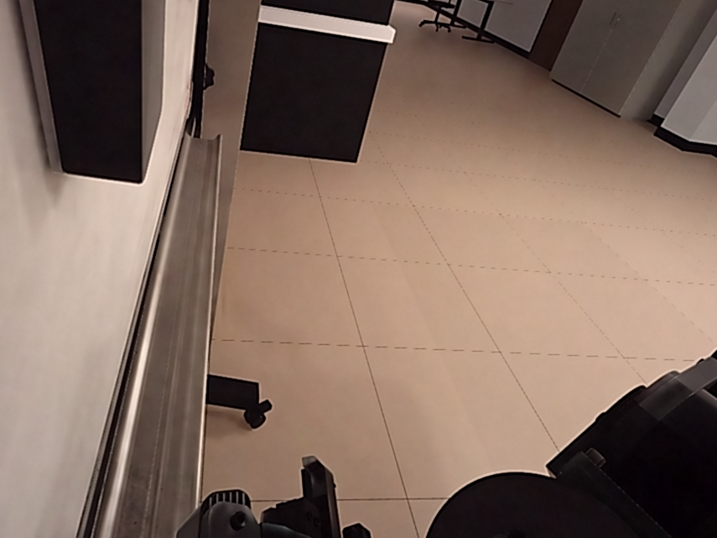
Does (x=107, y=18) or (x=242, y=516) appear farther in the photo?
(x=242, y=516)

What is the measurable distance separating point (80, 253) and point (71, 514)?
0.518 feet

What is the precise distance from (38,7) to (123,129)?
3.7cm

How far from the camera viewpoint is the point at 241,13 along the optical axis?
3.267 feet

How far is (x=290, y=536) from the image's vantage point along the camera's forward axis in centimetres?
19.1

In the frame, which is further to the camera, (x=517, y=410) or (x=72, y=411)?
(x=517, y=410)

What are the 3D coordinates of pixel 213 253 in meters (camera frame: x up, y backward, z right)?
(0.020, -0.572, -0.183)

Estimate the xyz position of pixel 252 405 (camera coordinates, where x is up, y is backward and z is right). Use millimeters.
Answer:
(-419, -1469, -339)

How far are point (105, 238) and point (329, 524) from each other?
196 mm

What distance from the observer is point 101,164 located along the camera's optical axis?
0.141 metres

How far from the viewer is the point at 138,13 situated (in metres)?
0.109

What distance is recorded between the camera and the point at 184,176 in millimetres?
729

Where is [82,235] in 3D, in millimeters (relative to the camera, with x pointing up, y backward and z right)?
(15, -196, -123)

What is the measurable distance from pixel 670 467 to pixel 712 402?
3.2 cm

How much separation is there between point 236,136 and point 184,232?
2.042 feet

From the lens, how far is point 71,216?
0.175 m

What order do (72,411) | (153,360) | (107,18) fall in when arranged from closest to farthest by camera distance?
1. (107,18)
2. (72,411)
3. (153,360)

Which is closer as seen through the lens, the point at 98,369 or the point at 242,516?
the point at 242,516

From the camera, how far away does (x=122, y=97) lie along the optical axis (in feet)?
0.408

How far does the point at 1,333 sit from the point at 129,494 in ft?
0.904

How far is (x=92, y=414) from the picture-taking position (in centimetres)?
27.7

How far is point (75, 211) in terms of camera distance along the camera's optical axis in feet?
0.587

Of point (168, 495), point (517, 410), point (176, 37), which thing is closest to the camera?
point (168, 495)
